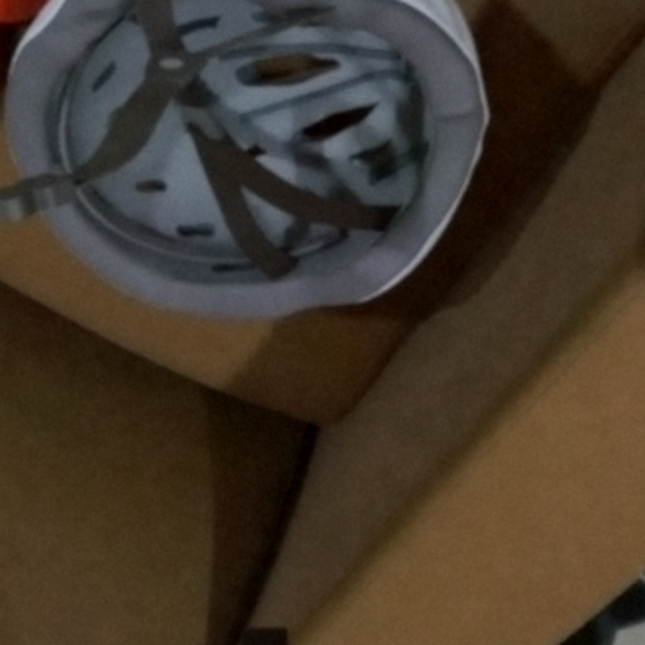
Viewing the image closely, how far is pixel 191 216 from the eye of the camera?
23.72 inches

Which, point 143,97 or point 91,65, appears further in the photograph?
point 91,65

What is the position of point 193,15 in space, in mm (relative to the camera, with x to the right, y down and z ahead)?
(-70, -166, 558)

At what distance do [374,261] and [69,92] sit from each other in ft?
0.580

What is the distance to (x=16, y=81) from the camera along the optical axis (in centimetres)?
50.6

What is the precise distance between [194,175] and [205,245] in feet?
0.147

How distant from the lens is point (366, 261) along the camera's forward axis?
521mm

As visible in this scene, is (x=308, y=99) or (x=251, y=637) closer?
(x=251, y=637)

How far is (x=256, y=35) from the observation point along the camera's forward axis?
1.383 ft

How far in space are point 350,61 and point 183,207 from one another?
129 millimetres

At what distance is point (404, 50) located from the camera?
470mm

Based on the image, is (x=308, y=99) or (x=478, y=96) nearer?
(x=478, y=96)

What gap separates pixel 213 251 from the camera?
58.4 centimetres

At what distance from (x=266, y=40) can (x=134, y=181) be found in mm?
110

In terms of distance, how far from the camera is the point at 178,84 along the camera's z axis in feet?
1.300

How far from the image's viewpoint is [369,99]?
0.569 meters

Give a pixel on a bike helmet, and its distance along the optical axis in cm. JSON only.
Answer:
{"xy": [132, 116], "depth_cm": 37.5}

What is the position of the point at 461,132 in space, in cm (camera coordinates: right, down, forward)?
(6.6, -9.0, 49.0)
